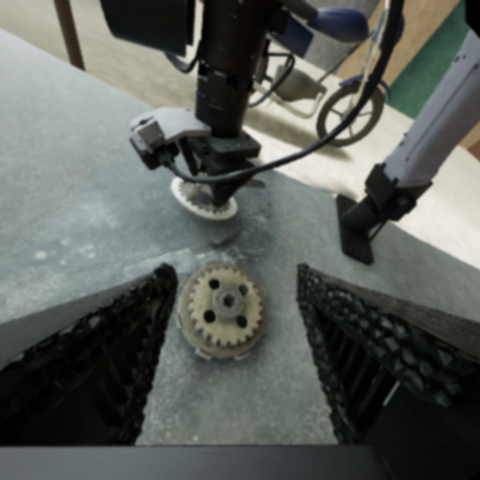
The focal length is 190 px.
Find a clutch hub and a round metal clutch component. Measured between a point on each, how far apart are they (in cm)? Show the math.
Clutch hub: pixel (224, 326), depth ≈ 21.1 cm
Round metal clutch component: pixel (191, 333), depth ≈ 20.5 cm
Difference across the image ≈ 3.5 cm
Depth difference = 21.1 - 20.5 = 0.6 cm
Distance = √(difference across the image² + depth difference²) = √(3.5² + 0.6²) = 3.6 cm
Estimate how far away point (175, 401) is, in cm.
18.4
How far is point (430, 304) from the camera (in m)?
0.391
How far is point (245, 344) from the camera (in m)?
0.216
